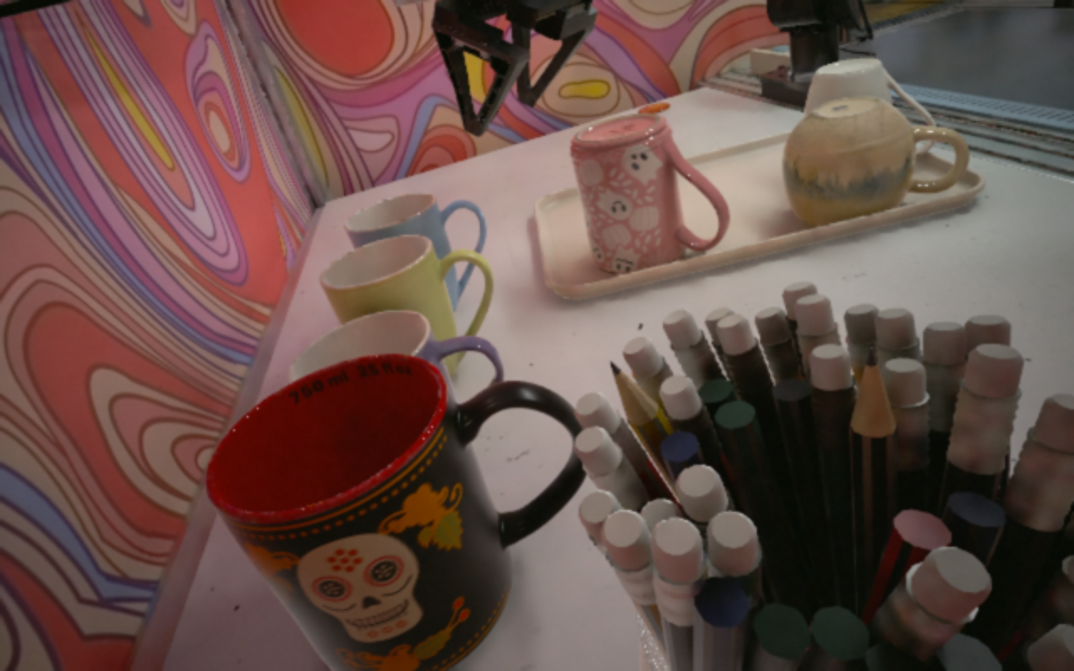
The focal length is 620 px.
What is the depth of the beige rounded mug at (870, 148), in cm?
52.8
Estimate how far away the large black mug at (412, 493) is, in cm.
24.4
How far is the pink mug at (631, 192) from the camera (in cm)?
51.7
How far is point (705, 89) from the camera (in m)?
1.084
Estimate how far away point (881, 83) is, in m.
0.557
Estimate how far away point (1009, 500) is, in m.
0.092
